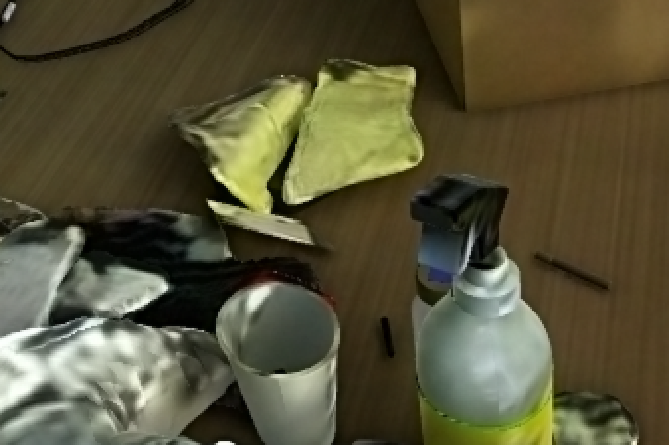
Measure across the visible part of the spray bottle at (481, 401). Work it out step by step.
Actual size: about 6.6 cm
Edge pixels: (419, 401), (552, 401)
Size in the image = 552 - 419 = 133 px
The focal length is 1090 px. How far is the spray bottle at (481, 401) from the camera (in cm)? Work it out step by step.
Distance from the camera = focal length * actual size / size in the image = 1090 * 6.6 / 133 = 54.1 cm
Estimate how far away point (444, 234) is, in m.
0.487
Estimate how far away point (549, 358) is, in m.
0.544
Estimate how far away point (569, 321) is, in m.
0.701
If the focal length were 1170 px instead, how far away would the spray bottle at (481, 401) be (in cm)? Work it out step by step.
Distance from the camera = focal length * actual size / size in the image = 1170 * 6.6 / 133 = 58.1 cm
